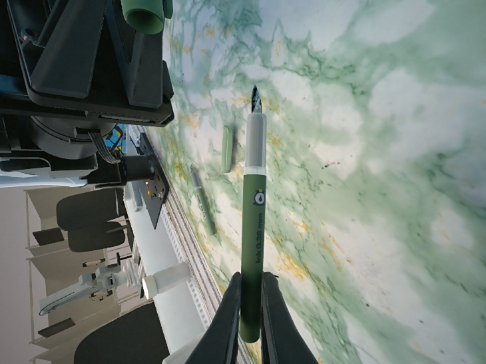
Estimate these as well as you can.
Looking at this photo, what's the depth of the green pen @ [209, 223], in centimetres?
=> Maybe 30.8 centimeters.
the depth at the light green pen cap @ [224, 158], in centimetres?
=> I'd say 24.2 centimeters.
Forward gap along the tool axis between gripper tips and the white bottle @ [164, 279], in centimetres?
=> Close to 18.8 centimeters.
How far must the arm move sideways so the gripper is aligned with the light green pen cap @ [224, 158], in centimetres?
=> 3.6 centimeters left to line up with the light green pen cap @ [224, 158].
To center the gripper on the white bottle @ [164, 279], go left or right?
=> It's left for the white bottle @ [164, 279].
